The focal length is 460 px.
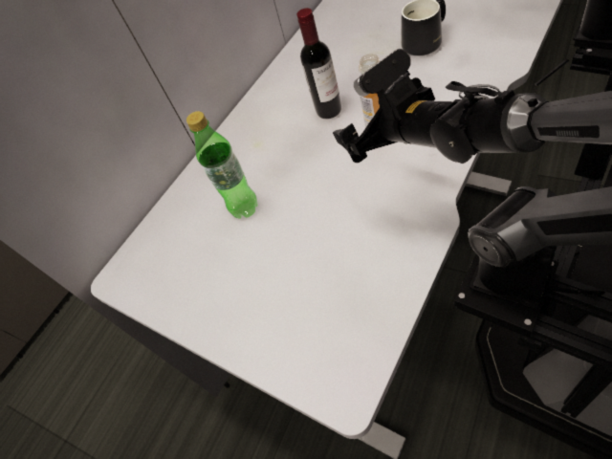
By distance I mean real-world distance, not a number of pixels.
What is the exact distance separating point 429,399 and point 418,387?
45mm

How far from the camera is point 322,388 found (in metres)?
0.70

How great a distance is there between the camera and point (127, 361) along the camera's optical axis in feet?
5.44

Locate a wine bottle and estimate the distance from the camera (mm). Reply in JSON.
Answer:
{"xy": [313, 47], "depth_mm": 899}

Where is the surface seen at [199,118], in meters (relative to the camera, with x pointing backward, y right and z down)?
(-0.740, -0.170, -0.177)

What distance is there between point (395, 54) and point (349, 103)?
45.6 centimetres

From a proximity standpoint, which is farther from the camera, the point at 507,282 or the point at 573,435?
the point at 573,435

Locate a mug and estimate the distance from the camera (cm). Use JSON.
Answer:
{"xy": [426, 28], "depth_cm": 102.1}

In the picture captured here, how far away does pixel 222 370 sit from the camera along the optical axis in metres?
1.46

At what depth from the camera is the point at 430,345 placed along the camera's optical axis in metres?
1.45

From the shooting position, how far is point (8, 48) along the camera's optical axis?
26.55 inches

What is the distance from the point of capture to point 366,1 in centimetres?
126.4

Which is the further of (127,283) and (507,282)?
(127,283)

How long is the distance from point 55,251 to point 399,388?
101.7cm

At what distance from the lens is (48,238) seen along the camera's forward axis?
81.8 cm

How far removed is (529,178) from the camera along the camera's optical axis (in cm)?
170.9

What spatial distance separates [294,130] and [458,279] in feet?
2.74

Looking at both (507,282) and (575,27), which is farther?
(575,27)

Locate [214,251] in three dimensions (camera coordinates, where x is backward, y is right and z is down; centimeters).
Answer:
(-89.3, -17.6, 4.3)

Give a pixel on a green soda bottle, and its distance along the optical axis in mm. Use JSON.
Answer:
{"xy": [214, 145], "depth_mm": 772}
